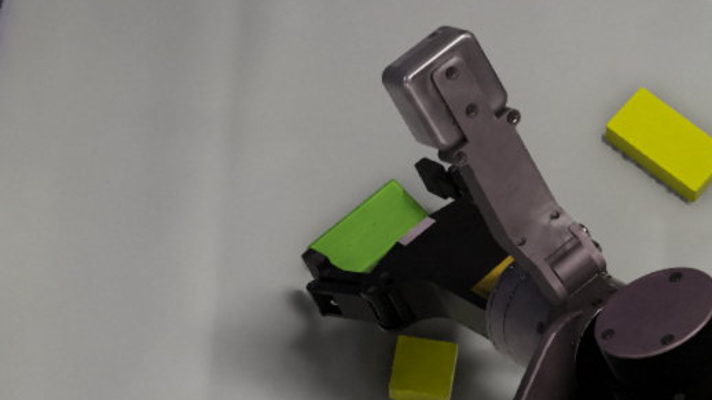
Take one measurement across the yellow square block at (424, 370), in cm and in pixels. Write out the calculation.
Real size ≈ 3.1 cm
Opposite edges: (393, 366), (453, 375)
Size in the image = √((453 − 393)² + (375 − 366)²) = 61 px
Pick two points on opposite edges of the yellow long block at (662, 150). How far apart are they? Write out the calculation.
Real size ≈ 3.3 cm
Opposite edges: (648, 170), (685, 119)
Size in the image = √((685 − 648)² + (170 − 119)²) = 63 px
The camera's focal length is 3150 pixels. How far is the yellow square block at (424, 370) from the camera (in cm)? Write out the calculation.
Distance from the camera = focal length × real size ÷ size in the image = 3150 × 3.1 ÷ 61 = 160.1 cm
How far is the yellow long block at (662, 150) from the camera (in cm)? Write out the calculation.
Distance from the camera = focal length × real size ÷ size in the image = 3150 × 3.3 ÷ 63 = 165.0 cm
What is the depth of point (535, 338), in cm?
143.7
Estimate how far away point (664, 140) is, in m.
1.65
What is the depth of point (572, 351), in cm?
141.3
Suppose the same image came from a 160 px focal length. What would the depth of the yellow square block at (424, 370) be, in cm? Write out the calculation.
Distance from the camera = focal length × real size ÷ size in the image = 160 × 3.1 ÷ 61 = 8.1 cm
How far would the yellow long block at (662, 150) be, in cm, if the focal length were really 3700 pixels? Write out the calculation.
Distance from the camera = focal length × real size ÷ size in the image = 3700 × 3.3 ÷ 63 = 193.8 cm
